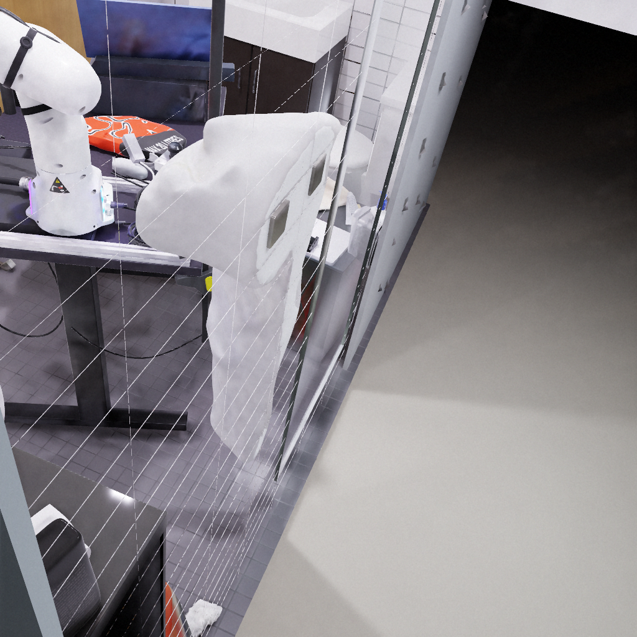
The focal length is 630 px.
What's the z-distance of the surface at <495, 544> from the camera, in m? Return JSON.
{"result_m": 1.97}
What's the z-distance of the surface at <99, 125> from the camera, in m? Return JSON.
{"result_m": 1.71}
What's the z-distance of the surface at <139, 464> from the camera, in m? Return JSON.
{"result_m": 1.92}
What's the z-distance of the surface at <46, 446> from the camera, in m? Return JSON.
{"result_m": 1.90}
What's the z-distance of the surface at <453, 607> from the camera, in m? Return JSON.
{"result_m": 1.80}
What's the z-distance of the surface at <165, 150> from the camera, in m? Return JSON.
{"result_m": 1.67}
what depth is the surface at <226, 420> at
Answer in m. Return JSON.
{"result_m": 1.26}
